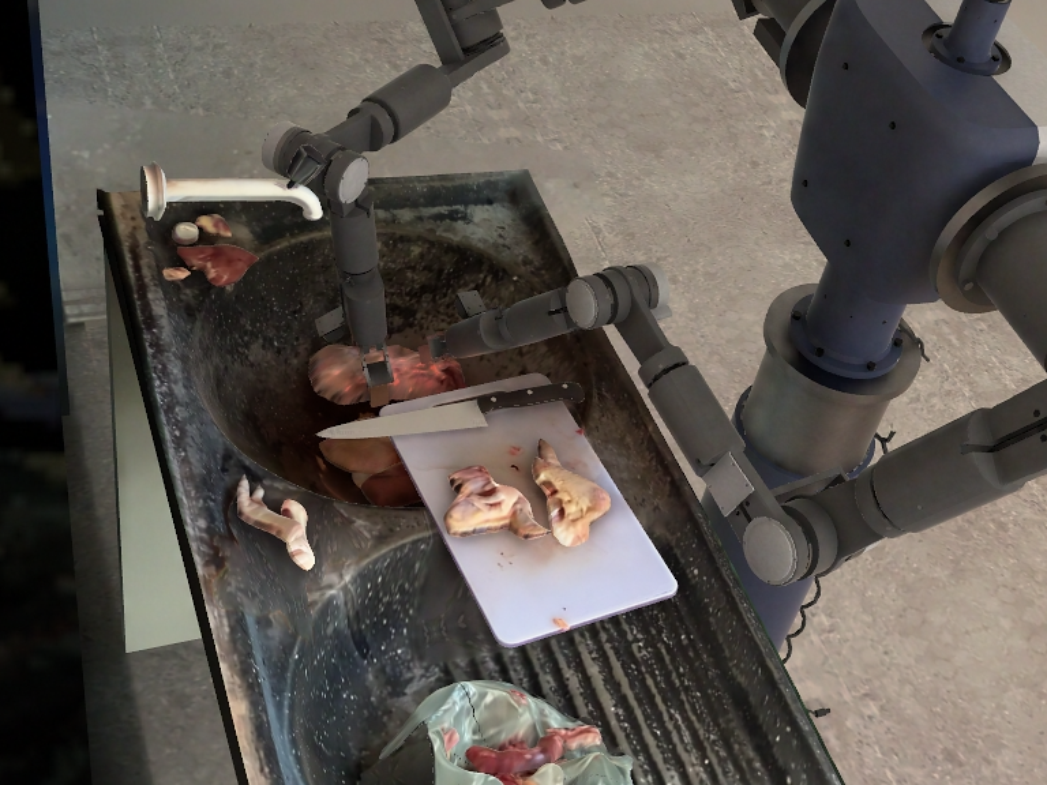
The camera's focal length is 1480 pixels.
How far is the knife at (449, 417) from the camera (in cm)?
166.3
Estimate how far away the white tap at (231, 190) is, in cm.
137.6
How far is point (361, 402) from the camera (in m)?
1.857
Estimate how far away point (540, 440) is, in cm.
161.9
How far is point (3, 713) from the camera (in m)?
1.514
